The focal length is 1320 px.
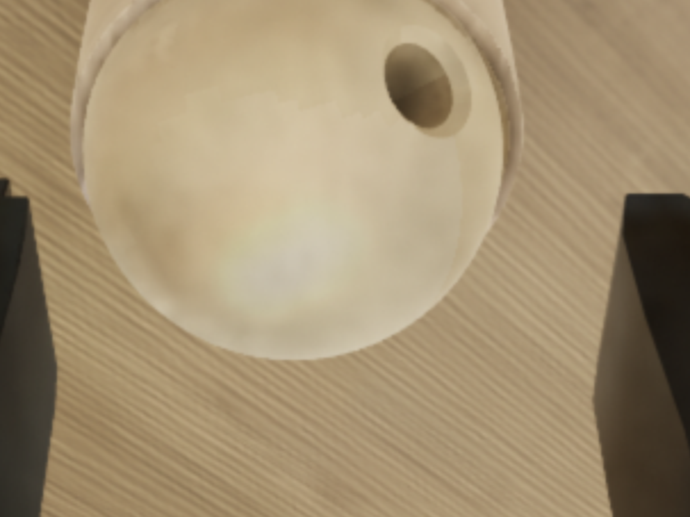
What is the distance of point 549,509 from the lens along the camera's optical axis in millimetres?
261

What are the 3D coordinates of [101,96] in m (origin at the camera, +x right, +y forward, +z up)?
(-0.023, 0.125, 0.015)

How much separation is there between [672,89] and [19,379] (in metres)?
0.126

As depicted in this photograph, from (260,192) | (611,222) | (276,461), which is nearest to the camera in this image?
(260,192)

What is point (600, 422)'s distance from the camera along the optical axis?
12.3 centimetres

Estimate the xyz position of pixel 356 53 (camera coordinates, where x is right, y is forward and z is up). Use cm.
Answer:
(0.1, 11.6, 1.8)

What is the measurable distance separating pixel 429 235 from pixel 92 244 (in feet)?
0.350

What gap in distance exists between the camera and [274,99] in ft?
0.375

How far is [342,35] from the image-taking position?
117 mm

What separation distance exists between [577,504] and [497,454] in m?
0.022

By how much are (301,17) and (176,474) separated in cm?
15.1

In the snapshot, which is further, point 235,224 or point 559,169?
point 559,169

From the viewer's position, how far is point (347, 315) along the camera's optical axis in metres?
0.123

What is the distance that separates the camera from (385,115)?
0.116 metres

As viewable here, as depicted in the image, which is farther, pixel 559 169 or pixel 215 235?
pixel 559 169

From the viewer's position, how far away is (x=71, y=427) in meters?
0.243

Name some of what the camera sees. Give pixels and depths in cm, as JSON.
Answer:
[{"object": "wooden ball", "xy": [317, 92], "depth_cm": 11.5}]

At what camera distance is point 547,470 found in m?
0.254
